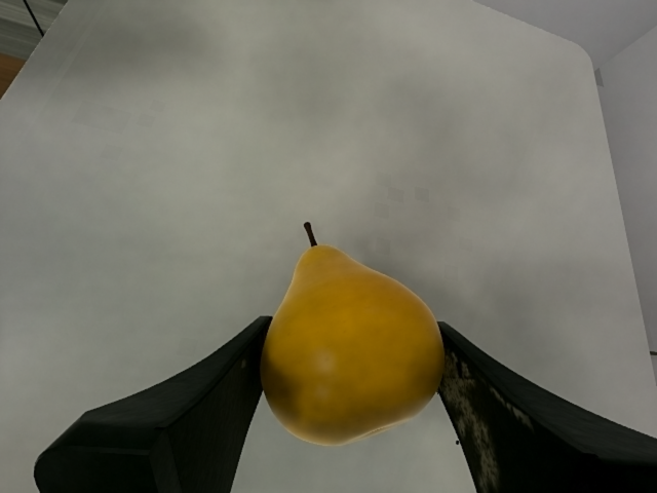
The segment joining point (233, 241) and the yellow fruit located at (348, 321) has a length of 14.3cm.
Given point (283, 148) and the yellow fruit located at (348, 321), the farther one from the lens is point (283, 148).
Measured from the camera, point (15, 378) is 14.9cm away.
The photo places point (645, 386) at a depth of 24.2cm.
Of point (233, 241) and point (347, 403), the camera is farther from point (233, 241).
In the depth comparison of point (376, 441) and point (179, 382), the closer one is point (179, 382).
